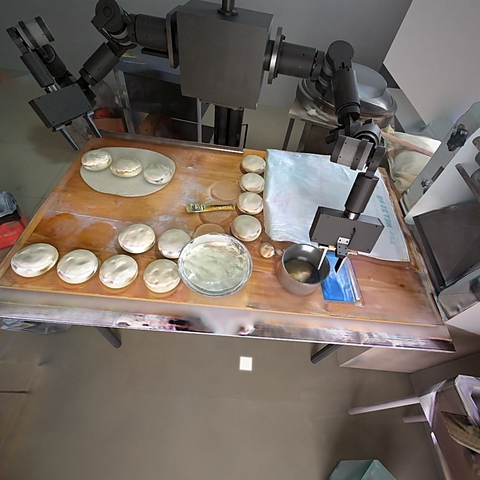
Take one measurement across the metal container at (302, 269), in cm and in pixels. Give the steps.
Physical size ≈ 13.1 cm
Edge pixels: (284, 251), (318, 285)
Size in pixels = √((318 − 284)² + (285 − 251)²) = 48 px
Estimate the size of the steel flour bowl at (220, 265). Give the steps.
Physical size ≈ 20.6 cm
Edge pixels: (177, 264), (252, 264)
Size in pixels = 252 − 177 = 75 px
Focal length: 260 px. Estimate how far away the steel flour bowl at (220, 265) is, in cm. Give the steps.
Distance = focal length × physical size ÷ size in pixels = 260 × 20.6 ÷ 75 = 71.4 cm
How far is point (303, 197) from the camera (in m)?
0.951
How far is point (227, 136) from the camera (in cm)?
138.0
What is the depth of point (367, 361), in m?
1.309
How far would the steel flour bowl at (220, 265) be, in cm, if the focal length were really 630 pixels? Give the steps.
Distance = focal length × physical size ÷ size in pixels = 630 × 20.6 ÷ 75 = 173.0 cm
